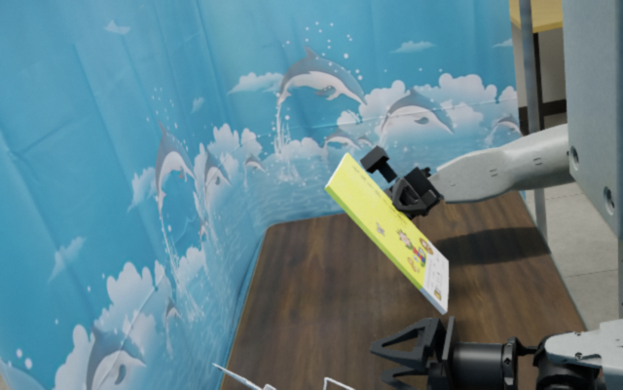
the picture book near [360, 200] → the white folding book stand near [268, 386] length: 12.1 in
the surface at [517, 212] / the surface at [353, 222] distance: 14.3 in
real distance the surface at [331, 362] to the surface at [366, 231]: 11.9 in
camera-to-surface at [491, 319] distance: 41.3 in
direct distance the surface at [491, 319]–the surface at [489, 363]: 14.1 in
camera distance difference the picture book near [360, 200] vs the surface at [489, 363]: 7.4 in
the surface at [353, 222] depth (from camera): 57.4 in
